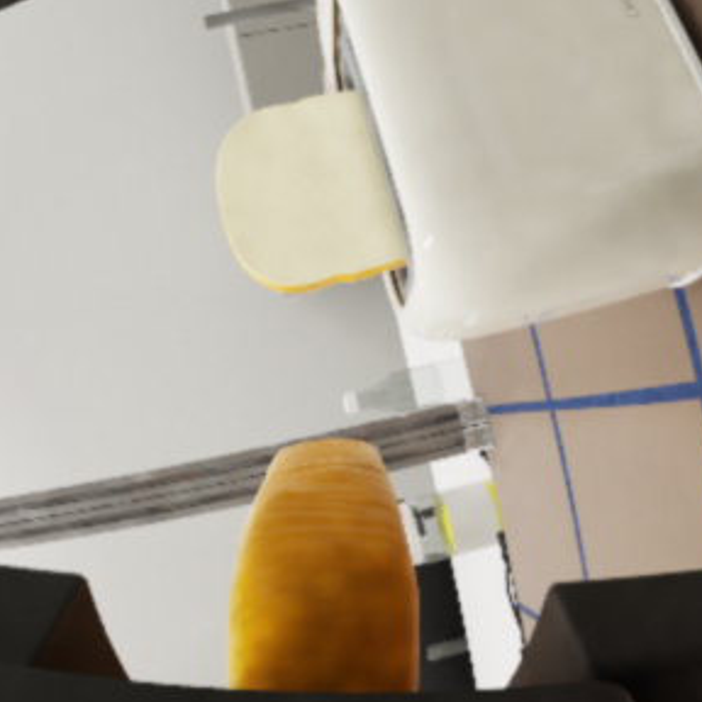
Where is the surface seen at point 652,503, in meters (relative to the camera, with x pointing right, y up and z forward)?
(0.211, -0.107, 0.454)

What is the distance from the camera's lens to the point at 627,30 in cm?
28.5

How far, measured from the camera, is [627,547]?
19.76 inches

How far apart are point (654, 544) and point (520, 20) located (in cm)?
36.2

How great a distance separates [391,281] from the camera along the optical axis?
14.78 inches

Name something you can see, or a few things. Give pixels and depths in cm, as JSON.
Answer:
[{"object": "bread slice", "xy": [327, 223], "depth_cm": 34.8}, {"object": "white toaster", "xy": [554, 162], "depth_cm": 27.1}]

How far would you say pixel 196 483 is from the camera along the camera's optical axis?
30.61 inches

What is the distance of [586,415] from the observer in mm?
539

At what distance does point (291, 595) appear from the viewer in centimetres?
11.5

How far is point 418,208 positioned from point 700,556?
0.300 m

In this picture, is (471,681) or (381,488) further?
(471,681)

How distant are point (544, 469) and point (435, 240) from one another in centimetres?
43.9

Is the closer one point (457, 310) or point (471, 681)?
point (457, 310)

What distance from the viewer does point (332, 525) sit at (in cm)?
12.9

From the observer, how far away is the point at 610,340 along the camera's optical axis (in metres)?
0.474

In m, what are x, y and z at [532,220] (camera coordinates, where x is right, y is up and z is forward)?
(0.072, 0.051, 0.270)

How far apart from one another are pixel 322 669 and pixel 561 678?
0.072 m
